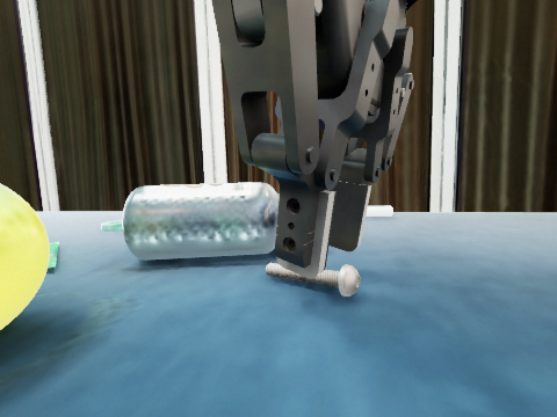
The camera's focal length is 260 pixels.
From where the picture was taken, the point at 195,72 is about 647 mm away.
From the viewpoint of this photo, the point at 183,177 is 688 mm away.
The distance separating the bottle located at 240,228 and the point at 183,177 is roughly 564 mm.
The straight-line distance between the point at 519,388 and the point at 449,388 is 18 mm.
